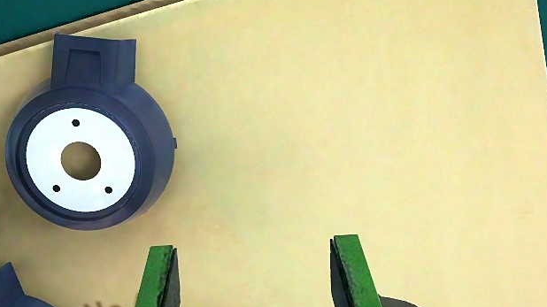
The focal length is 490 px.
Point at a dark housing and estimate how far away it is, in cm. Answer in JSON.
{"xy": [142, 147], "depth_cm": 26.0}
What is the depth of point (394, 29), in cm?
27.1
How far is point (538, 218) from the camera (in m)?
0.299
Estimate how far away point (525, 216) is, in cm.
29.9
